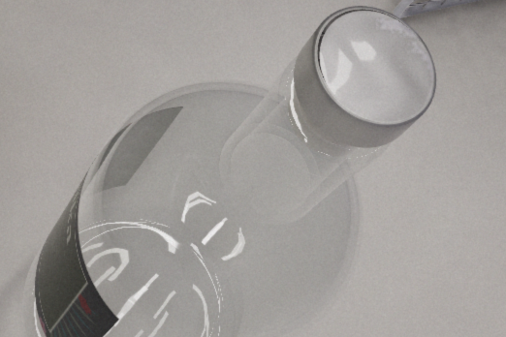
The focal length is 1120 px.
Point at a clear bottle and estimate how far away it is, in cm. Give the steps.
Position in the image: (195, 174)
Edge pixels: (100, 151), (301, 336)
Size in the image = √((301 - 100)² + (336 - 151)²) = 273 px
Real size ≈ 8.5 cm
Depth = focal length · real size / size in the image = 1120 · 8.5 / 273 = 34.9 cm
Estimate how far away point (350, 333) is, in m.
0.52
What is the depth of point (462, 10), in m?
0.60
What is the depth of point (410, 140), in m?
0.56
